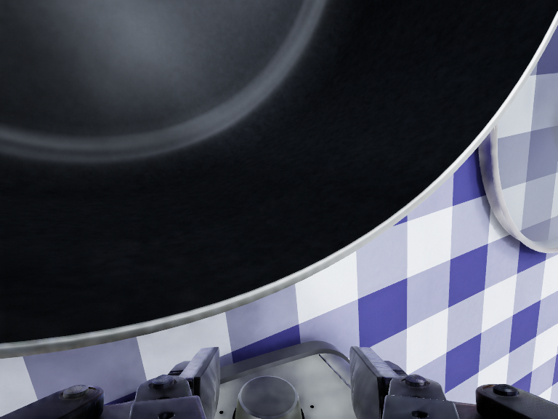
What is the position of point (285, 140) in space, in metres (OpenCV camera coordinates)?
(0.003, -0.028, 0.153)

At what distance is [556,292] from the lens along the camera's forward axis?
371 millimetres

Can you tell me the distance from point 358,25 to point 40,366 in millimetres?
200

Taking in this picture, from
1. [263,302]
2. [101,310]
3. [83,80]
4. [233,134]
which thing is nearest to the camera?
[101,310]

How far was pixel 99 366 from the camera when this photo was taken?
0.560 ft

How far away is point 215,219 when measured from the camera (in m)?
0.108

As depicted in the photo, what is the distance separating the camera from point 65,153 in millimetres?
142

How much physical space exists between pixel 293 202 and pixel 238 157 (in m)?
0.059

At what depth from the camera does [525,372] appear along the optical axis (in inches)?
14.79

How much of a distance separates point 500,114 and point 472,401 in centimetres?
33.2

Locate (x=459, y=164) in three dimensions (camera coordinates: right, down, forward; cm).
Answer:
(4.3, -1.1, 9.1)

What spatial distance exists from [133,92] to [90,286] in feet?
0.331

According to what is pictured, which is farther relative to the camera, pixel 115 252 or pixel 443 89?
pixel 443 89

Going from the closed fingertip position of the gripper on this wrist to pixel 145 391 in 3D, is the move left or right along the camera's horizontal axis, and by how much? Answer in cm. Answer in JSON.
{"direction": "left", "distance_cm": 3.3}

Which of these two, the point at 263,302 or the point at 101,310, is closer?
the point at 101,310

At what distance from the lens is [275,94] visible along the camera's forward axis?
0.175 m

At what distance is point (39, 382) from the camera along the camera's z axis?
0.525ft

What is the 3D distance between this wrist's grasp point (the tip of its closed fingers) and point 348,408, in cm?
5.4

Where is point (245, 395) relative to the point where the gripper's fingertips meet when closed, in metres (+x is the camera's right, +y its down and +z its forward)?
(-0.017, 0.019, 0.023)

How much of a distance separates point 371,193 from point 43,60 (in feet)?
0.403

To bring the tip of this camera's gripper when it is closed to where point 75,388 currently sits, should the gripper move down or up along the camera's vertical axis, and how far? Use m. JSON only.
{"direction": "up", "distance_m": 0.019}

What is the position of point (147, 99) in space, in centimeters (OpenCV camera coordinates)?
(-5.3, -4.4, 15.3)

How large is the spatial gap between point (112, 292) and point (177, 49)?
0.116m

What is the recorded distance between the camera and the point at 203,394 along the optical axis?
102 millimetres

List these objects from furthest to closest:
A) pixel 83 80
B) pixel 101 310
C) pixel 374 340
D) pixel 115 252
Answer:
pixel 374 340, pixel 83 80, pixel 115 252, pixel 101 310

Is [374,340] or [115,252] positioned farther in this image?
[374,340]

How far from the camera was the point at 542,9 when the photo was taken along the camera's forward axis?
10.2 centimetres
